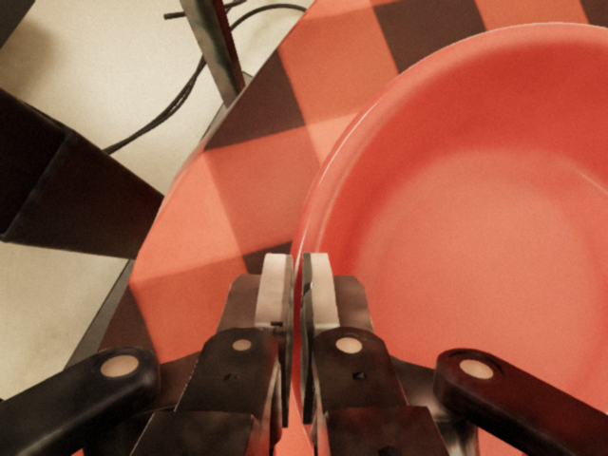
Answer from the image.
When you look at this photo, can you tell me which of the two, the spot at column 322, row 160 or the spot at column 135, row 240, is positioned farther away from the camera that took it? Format: JSON
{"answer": "spot at column 135, row 240"}
At what distance from the camera does the spot at column 272, row 237 appear? Use centimeters. Roughly is fine. Format: JSON
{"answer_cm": 20}
Report the depth value at the spot at column 242, row 101. Use centimeters. Roughly is fine. Format: JSON
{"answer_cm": 20}
What's the distance from my viewpoint to the spot at column 585, row 235? Use centimeters. Roughly is fine. Format: JSON
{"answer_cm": 19}
